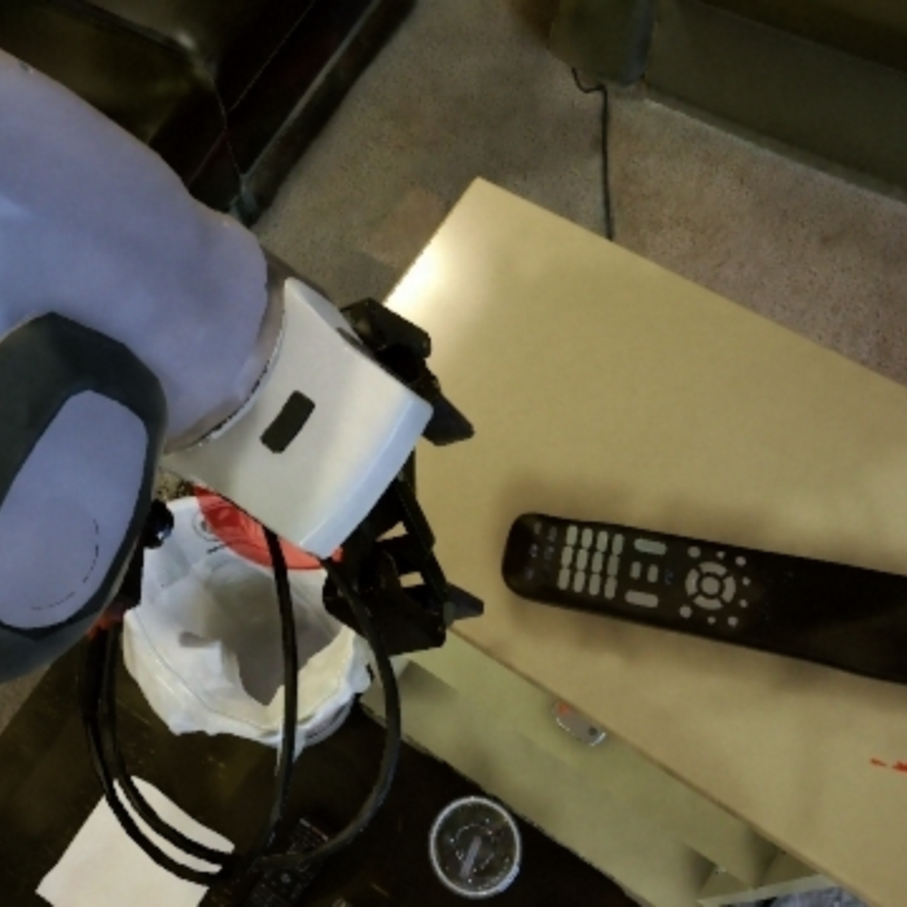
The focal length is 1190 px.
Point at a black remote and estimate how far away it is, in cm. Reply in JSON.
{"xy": [842, 613], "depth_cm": 61.5}
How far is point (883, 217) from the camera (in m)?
1.950
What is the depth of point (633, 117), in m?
2.090
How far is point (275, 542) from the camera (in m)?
0.433
